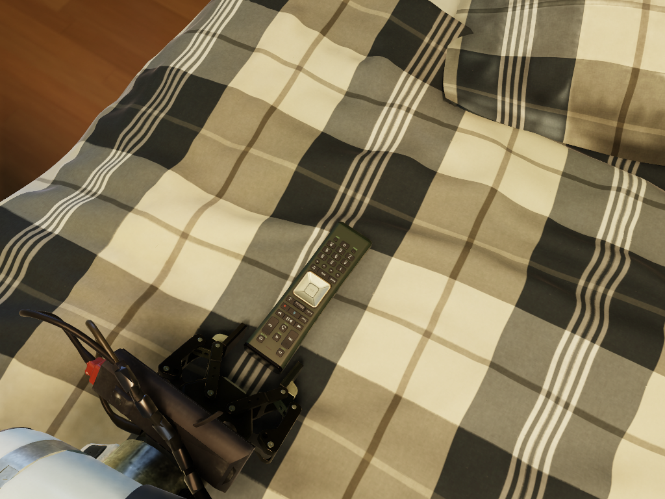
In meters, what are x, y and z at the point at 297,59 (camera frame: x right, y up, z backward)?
(-0.050, 0.268, -0.735)

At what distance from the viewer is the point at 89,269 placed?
0.613m

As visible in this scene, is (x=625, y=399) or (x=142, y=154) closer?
(x=625, y=399)

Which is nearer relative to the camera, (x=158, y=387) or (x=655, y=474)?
(x=158, y=387)

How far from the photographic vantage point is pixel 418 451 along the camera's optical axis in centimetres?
55.6

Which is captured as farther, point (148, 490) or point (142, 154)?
point (142, 154)

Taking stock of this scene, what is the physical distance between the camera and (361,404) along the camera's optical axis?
1.894ft

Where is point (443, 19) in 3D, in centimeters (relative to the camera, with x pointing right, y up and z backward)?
(16.4, 34.0, -77.1)

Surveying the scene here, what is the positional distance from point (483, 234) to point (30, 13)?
5.068 feet

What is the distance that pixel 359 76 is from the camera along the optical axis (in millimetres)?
725

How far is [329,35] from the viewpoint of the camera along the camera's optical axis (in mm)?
759

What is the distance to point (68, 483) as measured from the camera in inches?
11.76

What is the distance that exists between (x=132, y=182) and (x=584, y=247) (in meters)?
0.554

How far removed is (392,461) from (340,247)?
23.9cm

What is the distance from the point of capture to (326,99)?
0.720 metres

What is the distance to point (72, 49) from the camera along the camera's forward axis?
1.492m

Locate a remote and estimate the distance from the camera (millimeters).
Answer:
[290,323], 578 millimeters

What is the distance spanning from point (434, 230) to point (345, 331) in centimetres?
17.1
